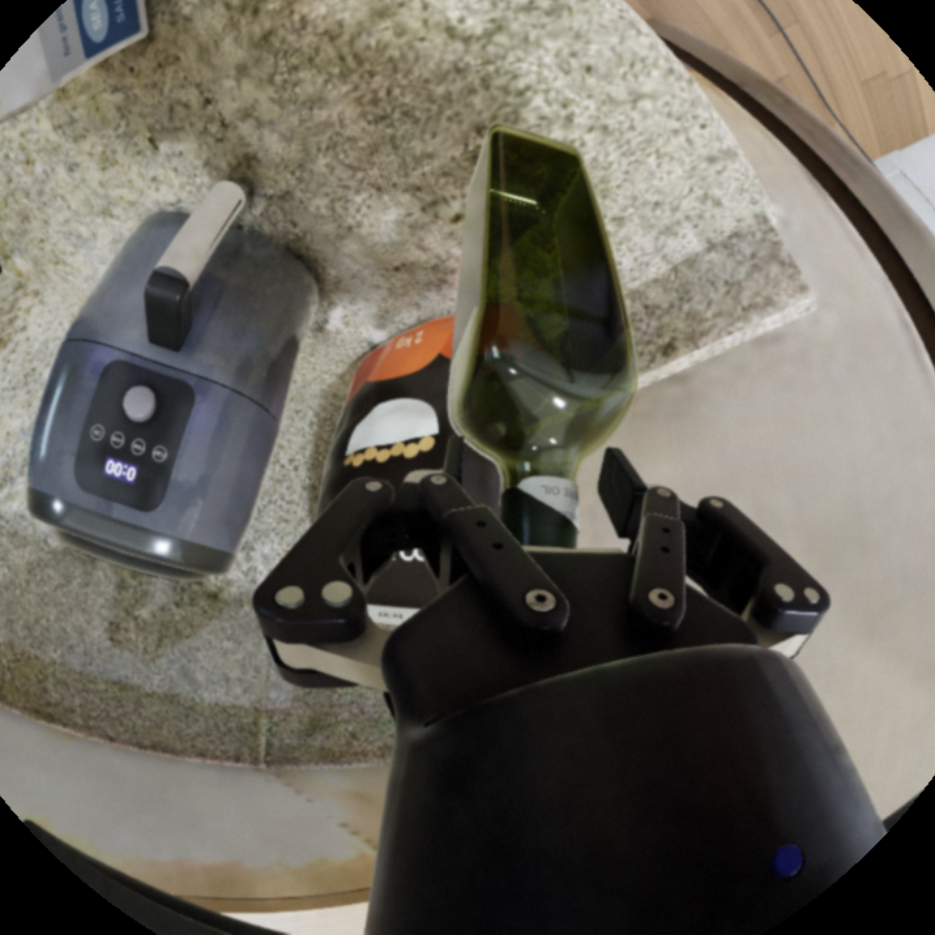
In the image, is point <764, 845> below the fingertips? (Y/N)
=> Y.
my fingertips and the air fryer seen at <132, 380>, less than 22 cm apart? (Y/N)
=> N.
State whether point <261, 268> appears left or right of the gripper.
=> left
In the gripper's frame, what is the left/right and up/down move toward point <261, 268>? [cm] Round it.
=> 22 left and 10 up
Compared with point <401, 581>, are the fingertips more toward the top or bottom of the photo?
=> Top.
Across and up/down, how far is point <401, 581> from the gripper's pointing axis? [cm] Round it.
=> 9 left and 20 down
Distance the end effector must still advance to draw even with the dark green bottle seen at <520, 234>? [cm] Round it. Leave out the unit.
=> 4
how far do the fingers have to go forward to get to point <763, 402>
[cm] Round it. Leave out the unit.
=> 10
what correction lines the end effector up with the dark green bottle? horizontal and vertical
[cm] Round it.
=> 0 left and 10 up
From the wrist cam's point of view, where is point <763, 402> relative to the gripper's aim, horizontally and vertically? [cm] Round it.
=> 20 right and 0 up
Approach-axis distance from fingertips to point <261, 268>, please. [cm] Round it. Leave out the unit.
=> 19
